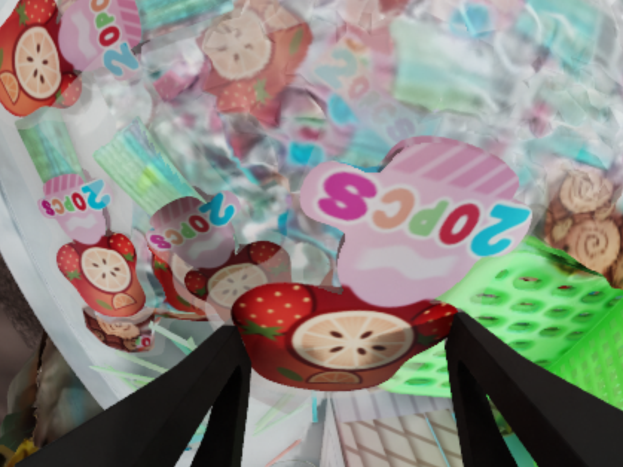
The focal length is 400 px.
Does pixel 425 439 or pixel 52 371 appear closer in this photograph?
pixel 425 439

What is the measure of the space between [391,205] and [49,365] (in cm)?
74.6

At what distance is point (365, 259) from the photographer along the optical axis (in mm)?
83

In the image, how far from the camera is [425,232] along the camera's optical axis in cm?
7.9

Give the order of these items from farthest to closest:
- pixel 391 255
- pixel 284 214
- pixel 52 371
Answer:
pixel 52 371 > pixel 284 214 > pixel 391 255

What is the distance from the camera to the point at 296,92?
0.486ft

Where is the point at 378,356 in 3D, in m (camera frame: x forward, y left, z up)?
(0.111, -0.019, -0.036)

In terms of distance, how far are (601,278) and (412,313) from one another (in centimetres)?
14.2

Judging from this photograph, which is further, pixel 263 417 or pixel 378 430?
pixel 263 417

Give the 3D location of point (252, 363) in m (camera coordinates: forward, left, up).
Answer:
(0.113, 0.018, -0.039)

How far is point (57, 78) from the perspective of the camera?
14.6 cm

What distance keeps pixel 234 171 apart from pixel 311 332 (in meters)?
0.104

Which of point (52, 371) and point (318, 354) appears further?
point (52, 371)

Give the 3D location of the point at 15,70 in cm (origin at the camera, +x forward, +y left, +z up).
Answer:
(14.1, 14.4, 7.4)

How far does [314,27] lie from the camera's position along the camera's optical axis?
0.130 metres

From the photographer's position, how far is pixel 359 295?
91mm

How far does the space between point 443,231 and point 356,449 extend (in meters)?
0.237

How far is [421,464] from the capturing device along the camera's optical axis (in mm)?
244

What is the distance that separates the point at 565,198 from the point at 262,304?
0.142m

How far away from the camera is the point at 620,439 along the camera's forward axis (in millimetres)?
40

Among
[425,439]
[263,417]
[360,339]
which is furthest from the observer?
[263,417]

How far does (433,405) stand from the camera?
0.945 ft

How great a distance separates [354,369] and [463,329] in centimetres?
3.9
